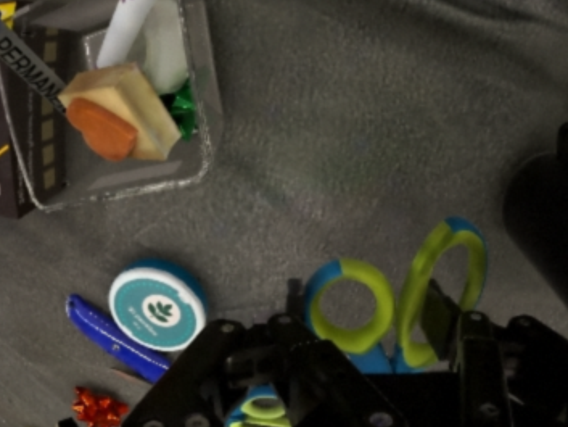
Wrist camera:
> Sideways and up-down adjustment to point the claw at the transparent container located at (66, 171)? Use a full sentence.
The lateral and vertical move bringing the gripper in line with the transparent container located at (66, 171) is 16.0 centimetres left and 6.1 centimetres up.
> Compute the x-y correction (tool frame, no approach) needed to point the gripper at the beige block located at (145, 132). Use a full sentence.
The end effector points straight at the beige block located at (145, 132) after shifting 10.2 centimetres left and 7.7 centimetres up.
> In this wrist-cam shot, is the surface at (317, 79) on the left or the right side of the fingers? Use a full sentence.
With the gripper as reference, the surface at (317, 79) sits to the left.
> How much more forward travel do the fingers need to be level with the transparent container located at (66, 171)? Use a full sentence.
Only counting the approach direction, the transparent container located at (66, 171) is forward of the fingertip plane by 2.6 centimetres.
